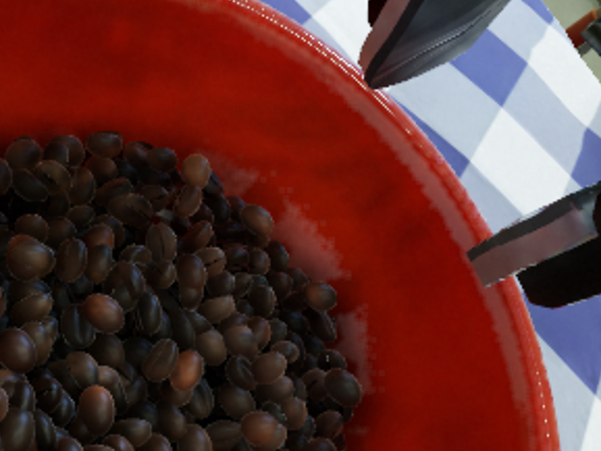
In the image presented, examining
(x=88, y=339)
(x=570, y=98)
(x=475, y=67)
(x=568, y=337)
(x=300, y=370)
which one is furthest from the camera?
(x=570, y=98)

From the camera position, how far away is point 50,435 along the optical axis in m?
0.129

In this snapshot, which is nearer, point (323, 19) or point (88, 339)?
point (88, 339)

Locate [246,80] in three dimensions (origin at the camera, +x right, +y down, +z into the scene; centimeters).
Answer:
(-1.3, -3.6, 17.2)

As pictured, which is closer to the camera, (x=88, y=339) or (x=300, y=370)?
(x=88, y=339)

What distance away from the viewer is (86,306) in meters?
0.146

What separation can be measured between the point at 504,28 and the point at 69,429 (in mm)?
283

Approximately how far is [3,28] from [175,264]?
0.065 m

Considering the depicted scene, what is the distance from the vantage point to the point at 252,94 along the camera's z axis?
175mm

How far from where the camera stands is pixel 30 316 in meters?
0.138

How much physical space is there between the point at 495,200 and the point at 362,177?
11.2 cm

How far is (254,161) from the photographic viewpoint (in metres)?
0.185

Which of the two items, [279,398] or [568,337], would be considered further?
[568,337]

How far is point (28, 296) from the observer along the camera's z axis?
14.2 centimetres

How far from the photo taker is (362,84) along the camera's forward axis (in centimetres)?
17.2

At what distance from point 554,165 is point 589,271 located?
0.726 ft

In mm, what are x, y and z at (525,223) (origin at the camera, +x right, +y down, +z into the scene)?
(31, 0, 103)

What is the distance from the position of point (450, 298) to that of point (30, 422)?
99 mm

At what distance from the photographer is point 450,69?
30.1 centimetres

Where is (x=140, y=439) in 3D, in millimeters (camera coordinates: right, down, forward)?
(-33, 44, 144)

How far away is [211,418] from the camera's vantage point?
16.4 cm

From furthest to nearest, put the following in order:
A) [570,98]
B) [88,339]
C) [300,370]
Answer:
[570,98], [300,370], [88,339]
